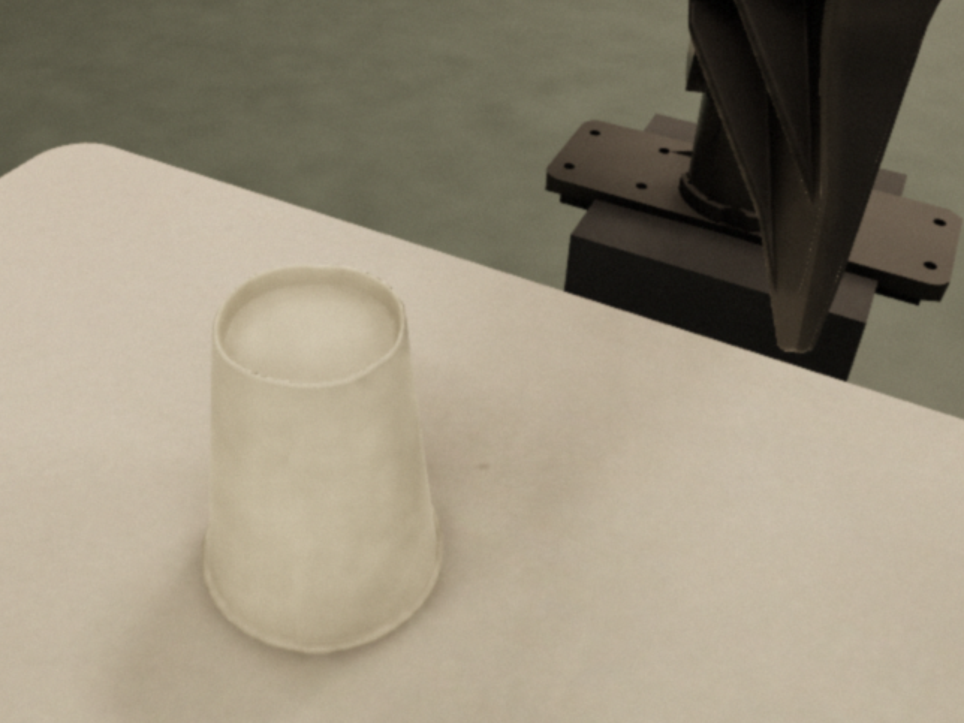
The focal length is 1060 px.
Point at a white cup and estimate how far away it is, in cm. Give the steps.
Pixel: (367, 521)
Opposite edges: (316, 653), (336, 265)
Span in the image = √((336 − 316)² + (653 − 265)²) = 389 px
Physical span ≈ 11.6 cm
Depth = focal length × physical span / span in the image = 1060 × 11.6 / 389 = 31.6 cm
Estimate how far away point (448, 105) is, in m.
2.096
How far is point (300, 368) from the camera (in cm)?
28.4
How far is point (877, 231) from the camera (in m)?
0.518
